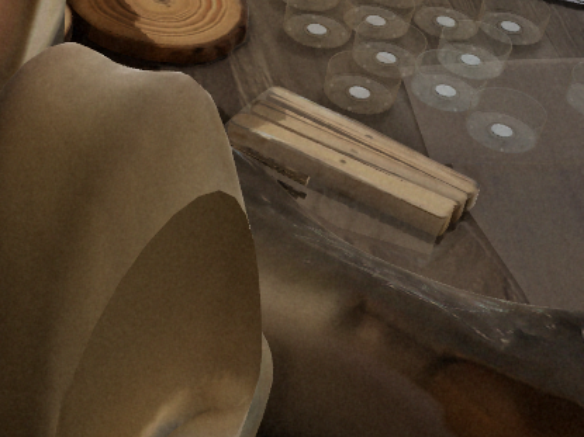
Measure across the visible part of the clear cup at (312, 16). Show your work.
Physical span ≈ 3.6 cm
Edges: (285, 10), (353, 27)
Span in the image = sqrt((353 - 285)^2 + (27 - 10)^2) = 70 px
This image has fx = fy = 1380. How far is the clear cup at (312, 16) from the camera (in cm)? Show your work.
Distance from the camera = focal length * physical span / span in the image = 1380 * 3.6 / 70 = 71.0 cm
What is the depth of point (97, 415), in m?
0.37
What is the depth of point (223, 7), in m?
0.73
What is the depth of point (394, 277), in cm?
49.7
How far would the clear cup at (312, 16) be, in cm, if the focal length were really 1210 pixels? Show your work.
Distance from the camera = focal length * physical span / span in the image = 1210 * 3.6 / 70 = 62.2 cm
